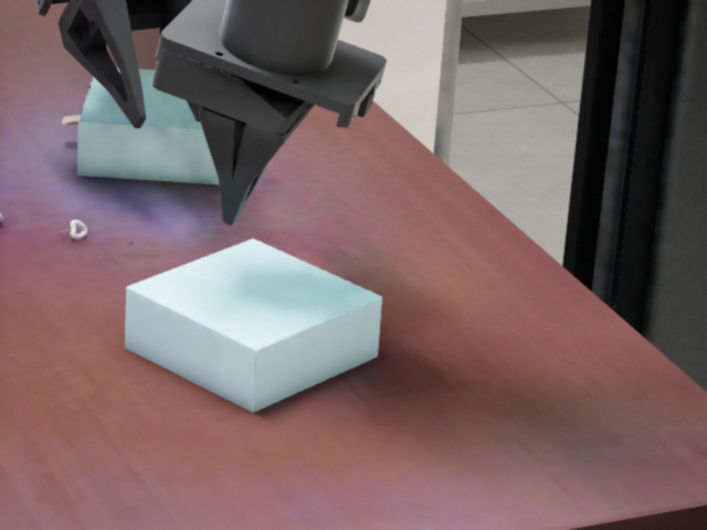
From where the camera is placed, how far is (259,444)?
3.946 ft

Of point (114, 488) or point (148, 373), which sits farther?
point (148, 373)

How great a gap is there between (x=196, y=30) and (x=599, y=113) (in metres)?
0.63

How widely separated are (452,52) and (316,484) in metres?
1.18

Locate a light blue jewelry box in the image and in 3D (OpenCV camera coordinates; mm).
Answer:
(254, 327), at (-49, 31, 1238)

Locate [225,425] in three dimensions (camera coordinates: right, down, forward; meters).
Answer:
(-0.062, 0.078, 1.218)

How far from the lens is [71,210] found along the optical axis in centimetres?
143.8

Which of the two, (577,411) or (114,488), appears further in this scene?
(577,411)

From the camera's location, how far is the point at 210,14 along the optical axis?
1.25 m

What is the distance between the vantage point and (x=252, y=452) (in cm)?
119.6

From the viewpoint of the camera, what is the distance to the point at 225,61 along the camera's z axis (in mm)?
1209

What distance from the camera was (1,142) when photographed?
1522 mm

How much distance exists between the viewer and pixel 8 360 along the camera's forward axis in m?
1.26

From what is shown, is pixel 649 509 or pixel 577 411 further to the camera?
pixel 577 411

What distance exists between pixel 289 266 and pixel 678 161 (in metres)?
0.53

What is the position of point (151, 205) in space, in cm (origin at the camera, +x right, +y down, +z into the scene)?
(-11.7, -3.4, 145.1)

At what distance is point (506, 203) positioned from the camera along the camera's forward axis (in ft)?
11.00

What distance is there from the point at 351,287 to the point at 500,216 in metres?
0.20
